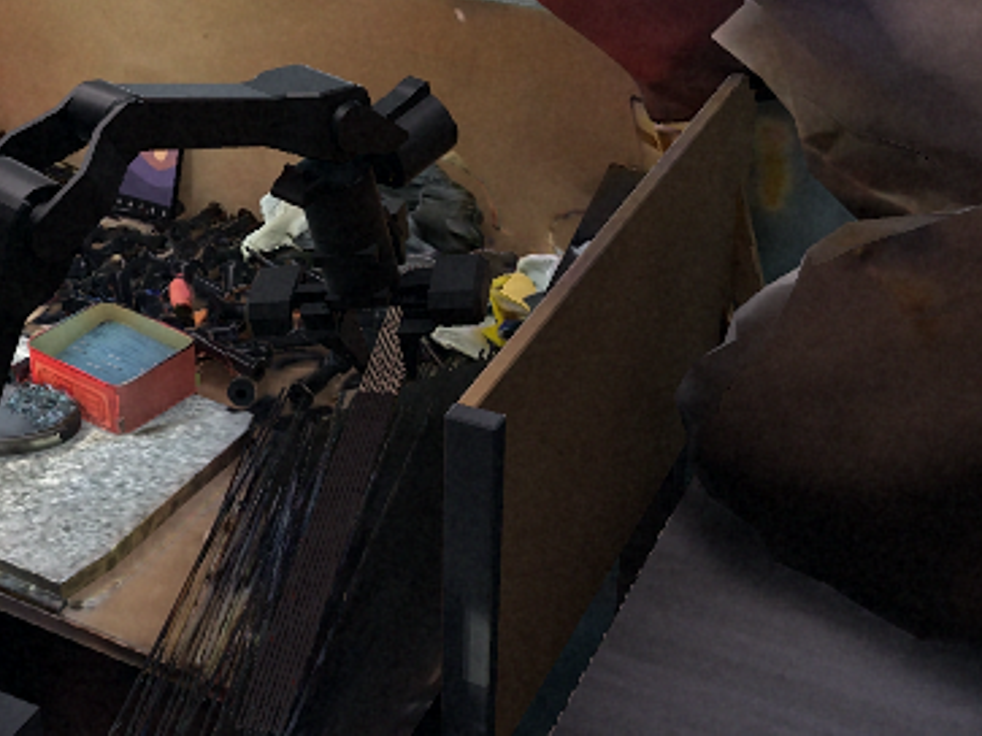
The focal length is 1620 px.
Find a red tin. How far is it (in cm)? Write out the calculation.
Pixel: (144, 407)
Endpoints: (66, 392), (182, 330)
Apparent size = sqrt((182 - 66)**2 + (392 - 330)**2) = 132 px
True size ~ 11.6 cm
Depth = focal length * true size / apparent size = 1620 * 11.6 / 132 = 142.4 cm
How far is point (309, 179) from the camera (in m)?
1.14
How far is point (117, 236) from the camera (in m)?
1.67
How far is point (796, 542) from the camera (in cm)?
117.0
